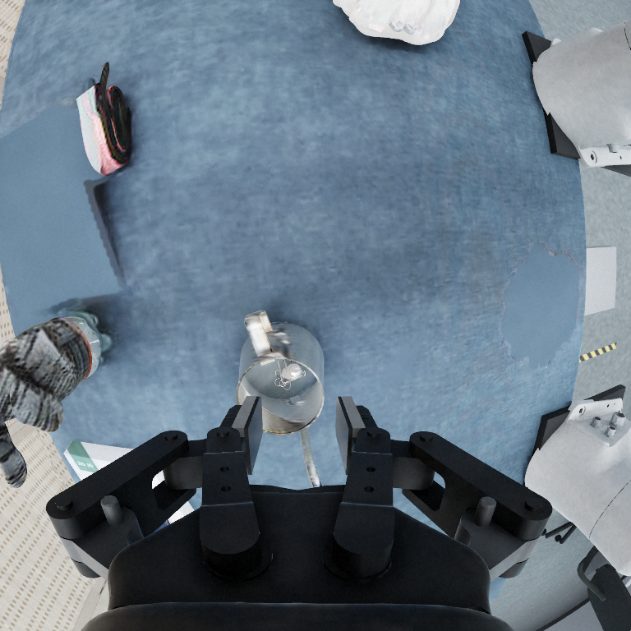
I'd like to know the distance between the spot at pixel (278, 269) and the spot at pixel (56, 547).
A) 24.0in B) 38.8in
B) 38.8in
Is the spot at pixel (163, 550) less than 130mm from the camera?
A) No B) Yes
B) Yes
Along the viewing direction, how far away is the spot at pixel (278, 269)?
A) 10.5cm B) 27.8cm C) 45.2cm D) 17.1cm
B) 27.8cm
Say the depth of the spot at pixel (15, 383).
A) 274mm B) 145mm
B) 145mm
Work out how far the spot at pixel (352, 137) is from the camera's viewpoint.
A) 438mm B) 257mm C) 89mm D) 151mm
B) 257mm
